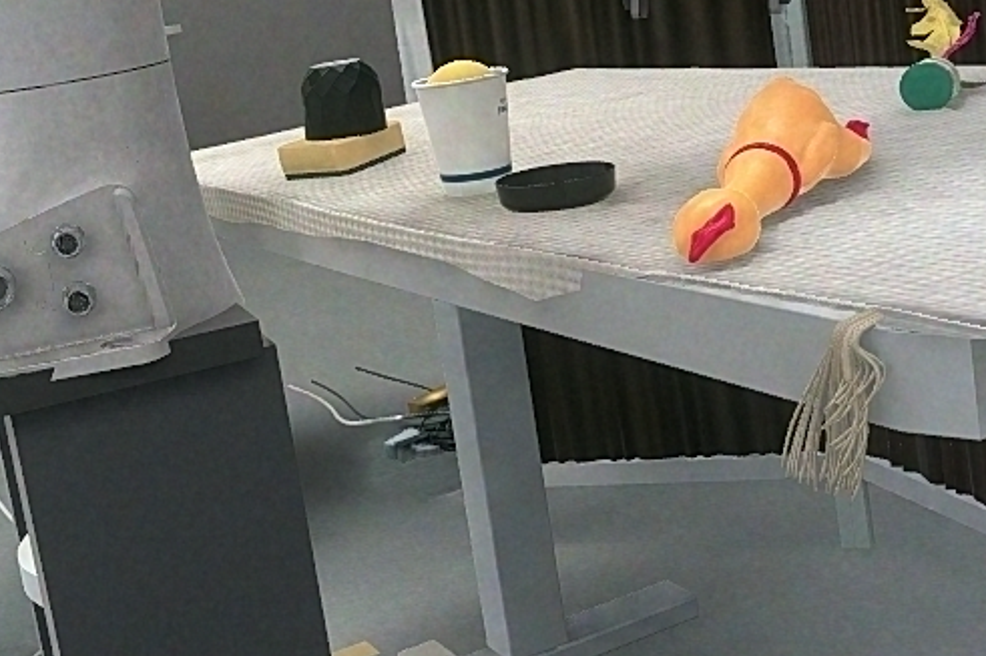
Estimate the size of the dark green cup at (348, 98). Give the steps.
Real size ≈ 7.2 cm
Edges: (301, 105), (381, 94)
Size in pixels = √((381 − 301)² + (105 − 94)²) = 81 px
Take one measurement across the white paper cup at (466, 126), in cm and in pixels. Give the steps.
Real size ≈ 8.6 cm
Edges: (460, 80), (476, 194)
Size in pixels = √((476 − 460)² + (194 − 80)²) = 115 px
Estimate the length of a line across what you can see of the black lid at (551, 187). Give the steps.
Real size ≈ 7.9 cm
Edges: (498, 195), (616, 179)
Size in pixels = √((616 − 498)² + (195 − 179)²) = 119 px
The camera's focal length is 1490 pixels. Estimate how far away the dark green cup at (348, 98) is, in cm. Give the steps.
Depth = focal length × real size / size in pixels = 1490 × 7.2 / 81 = 132.4 cm
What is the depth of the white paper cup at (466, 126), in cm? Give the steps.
Depth = focal length × real size / size in pixels = 1490 × 8.6 / 115 = 111.4 cm
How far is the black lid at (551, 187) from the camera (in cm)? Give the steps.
Depth = focal length × real size / size in pixels = 1490 × 7.9 / 119 = 98.9 cm
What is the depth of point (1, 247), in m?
0.745
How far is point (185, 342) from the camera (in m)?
0.749
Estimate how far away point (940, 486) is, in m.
1.814
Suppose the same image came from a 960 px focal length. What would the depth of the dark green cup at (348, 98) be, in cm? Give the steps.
Depth = focal length × real size / size in pixels = 960 × 7.2 / 81 = 85.3 cm
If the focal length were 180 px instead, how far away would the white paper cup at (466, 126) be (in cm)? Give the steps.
Depth = focal length × real size / size in pixels = 180 × 8.6 / 115 = 13.5 cm
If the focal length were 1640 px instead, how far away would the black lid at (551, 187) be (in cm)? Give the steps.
Depth = focal length × real size / size in pixels = 1640 × 7.9 / 119 = 108.9 cm
